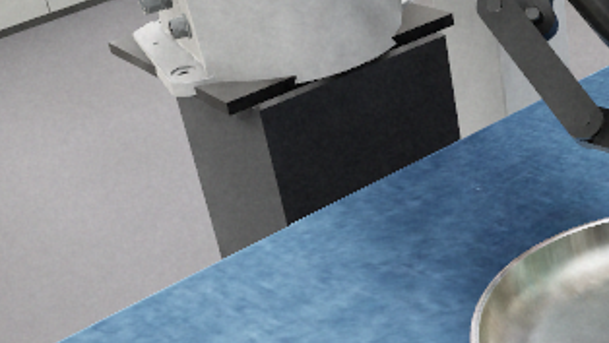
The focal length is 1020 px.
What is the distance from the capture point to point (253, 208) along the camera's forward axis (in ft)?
2.244

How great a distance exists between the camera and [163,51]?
713 mm

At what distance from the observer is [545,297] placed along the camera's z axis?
369mm

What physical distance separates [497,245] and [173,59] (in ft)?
1.118

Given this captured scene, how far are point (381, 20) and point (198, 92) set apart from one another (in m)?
0.123

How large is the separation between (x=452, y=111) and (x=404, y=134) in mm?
41

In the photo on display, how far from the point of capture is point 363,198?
47.5cm

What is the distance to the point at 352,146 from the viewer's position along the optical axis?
64.9 centimetres

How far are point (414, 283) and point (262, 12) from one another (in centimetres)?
26.8

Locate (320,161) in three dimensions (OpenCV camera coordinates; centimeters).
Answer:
(1.0, -0.6, 64.1)

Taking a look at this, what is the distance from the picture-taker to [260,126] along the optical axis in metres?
0.616

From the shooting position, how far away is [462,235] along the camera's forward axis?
426 mm

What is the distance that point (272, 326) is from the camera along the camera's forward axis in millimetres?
395

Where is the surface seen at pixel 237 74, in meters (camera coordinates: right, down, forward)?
(-0.041, -0.060, 0.636)

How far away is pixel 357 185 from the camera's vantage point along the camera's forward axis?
66.0cm

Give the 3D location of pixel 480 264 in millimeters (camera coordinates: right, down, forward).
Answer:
(70, 37, 404)
